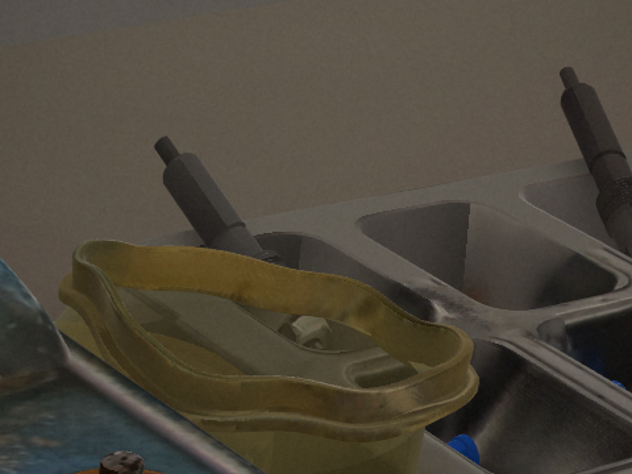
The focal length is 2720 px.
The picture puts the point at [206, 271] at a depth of 32.9 inches.
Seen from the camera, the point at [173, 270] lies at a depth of 32.7 inches.
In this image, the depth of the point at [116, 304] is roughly 29.2 inches.
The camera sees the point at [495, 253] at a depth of 41.0 inches.
